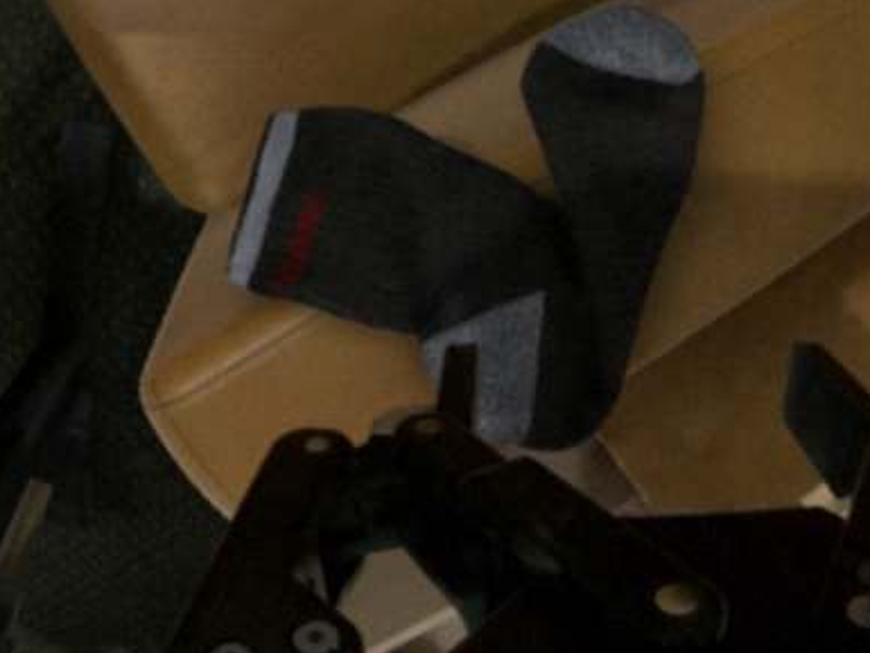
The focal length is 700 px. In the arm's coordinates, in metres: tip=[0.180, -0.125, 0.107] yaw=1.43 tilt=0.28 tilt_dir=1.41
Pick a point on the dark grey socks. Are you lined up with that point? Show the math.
Dark grey socks: at (575, 292)
Going straight down, the gripper lands at: (541, 275)
Offset right in the image ≈ 0.013 m
Offset up in the image ≈ -0.008 m
Image right, in the arm's axes = (cos(yaw), sin(yaw)) = (cos(1.43), sin(1.43)) = (0.140, 0.990)
Image up, in the arm's axes = (-sin(yaw), cos(yaw)) = (-0.990, 0.140)
Move = offset right × image right + offset up × image up = 0.013 × (0.140, 0.990) + (-0.008) × (-0.990, 0.140) = (0.010, 0.012) m
Target = tip + move = (0.180, -0.125) + (0.010, 0.012) = (0.190, -0.113) m
Length of the move = √(0.010² + 0.012²) = 0.016 m
Lined up (within 0.02 m)? 0.016 < 0.02, so yes
